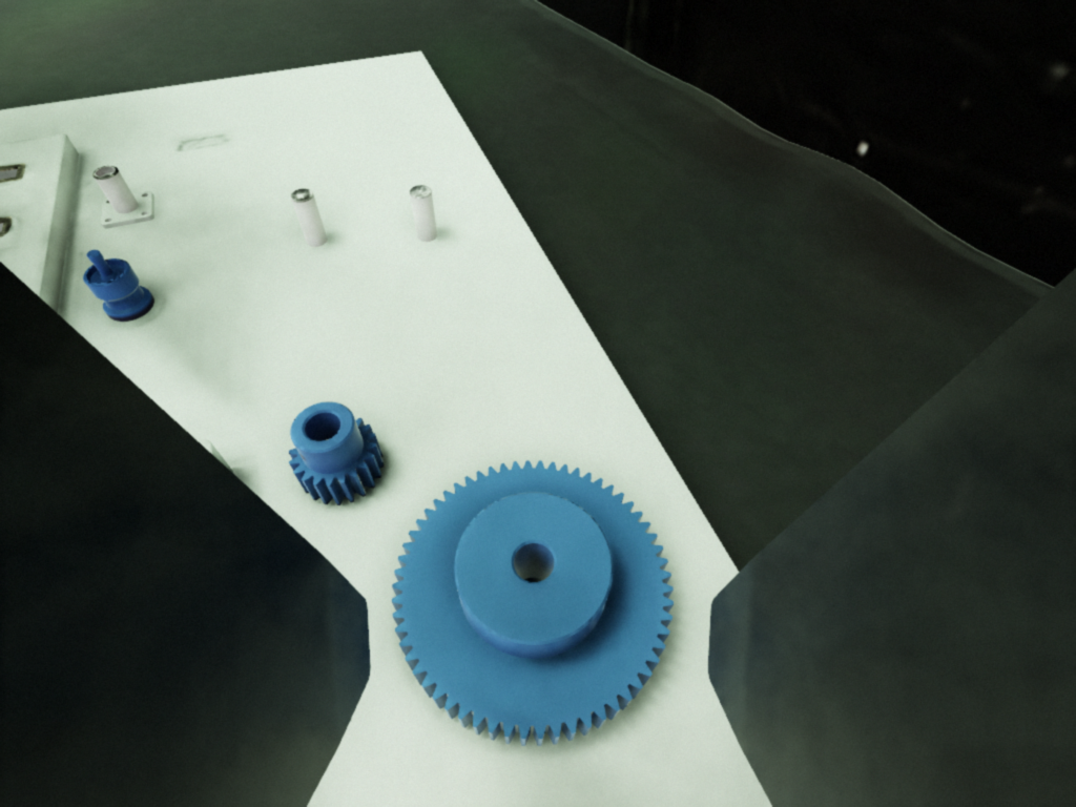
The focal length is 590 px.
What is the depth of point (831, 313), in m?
0.21
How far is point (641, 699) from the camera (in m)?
0.13
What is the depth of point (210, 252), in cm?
21.1
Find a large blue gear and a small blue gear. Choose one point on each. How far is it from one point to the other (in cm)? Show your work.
Large blue gear: at (495, 659), depth: about 12.1 cm
Small blue gear: at (338, 461), depth: about 14.3 cm
Difference in the image plane: about 5.5 cm
Depth difference = 14.3 - 12.1 = 2.2 cm
Straight-line distance = sqrt(difference in the image plane^2 + depth difference^2) = sqrt(5.5^2 + 2.2^2) = 5.9 cm
